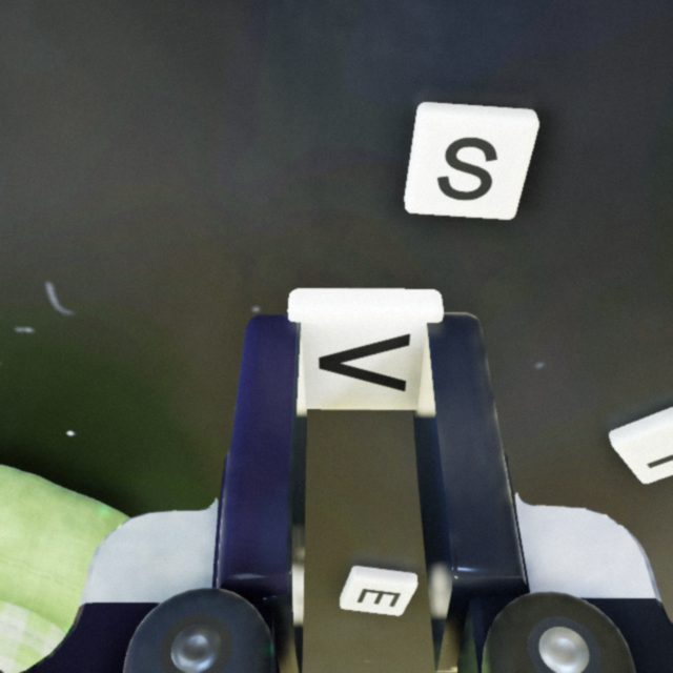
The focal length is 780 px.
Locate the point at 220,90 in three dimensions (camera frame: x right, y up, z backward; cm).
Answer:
(-1.8, 3.8, -12.0)

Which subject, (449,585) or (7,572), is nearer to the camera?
(449,585)

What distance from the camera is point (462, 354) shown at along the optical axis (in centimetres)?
8.9

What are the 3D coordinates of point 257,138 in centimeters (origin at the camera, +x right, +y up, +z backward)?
(-1.3, 3.2, -12.5)

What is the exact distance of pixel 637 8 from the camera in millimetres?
110

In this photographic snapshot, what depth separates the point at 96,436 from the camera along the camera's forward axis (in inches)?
7.06

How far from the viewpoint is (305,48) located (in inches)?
4.53

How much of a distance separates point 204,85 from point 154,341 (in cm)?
5.7

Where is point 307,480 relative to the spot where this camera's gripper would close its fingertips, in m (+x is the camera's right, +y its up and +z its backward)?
(-0.011, -0.030, -0.085)

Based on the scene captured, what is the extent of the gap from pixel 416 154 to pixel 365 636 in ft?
0.571

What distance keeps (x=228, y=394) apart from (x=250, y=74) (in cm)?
7.3

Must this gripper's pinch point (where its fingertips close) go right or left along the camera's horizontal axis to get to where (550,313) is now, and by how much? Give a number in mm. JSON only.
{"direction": "right", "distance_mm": 38}

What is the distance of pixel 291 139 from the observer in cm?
12.5

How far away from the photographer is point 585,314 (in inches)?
5.90

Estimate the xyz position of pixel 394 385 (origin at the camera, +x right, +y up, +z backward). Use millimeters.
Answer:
(8, -6, -101)

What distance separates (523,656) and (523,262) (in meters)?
0.091

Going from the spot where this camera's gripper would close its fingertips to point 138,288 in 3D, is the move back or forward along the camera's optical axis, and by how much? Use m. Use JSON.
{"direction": "forward", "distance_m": 0.045}

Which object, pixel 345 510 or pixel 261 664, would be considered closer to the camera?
pixel 261 664

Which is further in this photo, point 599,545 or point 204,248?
point 204,248

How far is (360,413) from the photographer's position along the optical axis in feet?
0.562

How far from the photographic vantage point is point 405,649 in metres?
0.250

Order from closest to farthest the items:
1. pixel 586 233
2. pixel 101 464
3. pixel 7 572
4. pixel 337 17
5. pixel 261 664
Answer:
pixel 261 664, pixel 337 17, pixel 586 233, pixel 7 572, pixel 101 464

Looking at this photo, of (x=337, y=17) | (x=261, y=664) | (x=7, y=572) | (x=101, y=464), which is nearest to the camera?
(x=261, y=664)

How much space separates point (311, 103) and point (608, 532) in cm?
7.8

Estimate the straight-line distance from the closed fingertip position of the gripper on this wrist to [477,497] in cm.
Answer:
3.2

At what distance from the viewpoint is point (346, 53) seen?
4.54 inches

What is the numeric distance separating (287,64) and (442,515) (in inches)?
2.87
